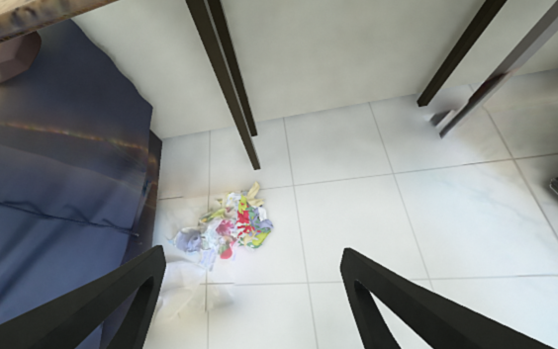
Query: Report the depth value at the fabric scraps located at <223, 221>.
A: 133.6 cm
B: 87.7 cm
Result: B
Query: How much more remote from the camera is point <463, 41> than point <82, 222>?
A: 67.9 cm
B: 34.2 cm
Result: B
Query: Estimate the distance between the camera and point <223, 248>.
A: 82.0 cm
B: 405.3 cm
C: 237.9 cm
D: 139.7 cm
Result: A
Query: I want to know how far point <77, 88> is from the camera.
A: 32.7 cm
B: 76.1 cm
C: 49.9 cm
Result: C
Query: How far into the scene is point <92, 46>, counting from the camera?
A: 58.3 cm
B: 143.7 cm
C: 91.6 cm
Result: A
Query: Estimate the camera's range to point <370, 287>.
A: 9.1 cm
B: 15.5 cm
C: 5.3 cm
D: 26.6 cm
Result: A
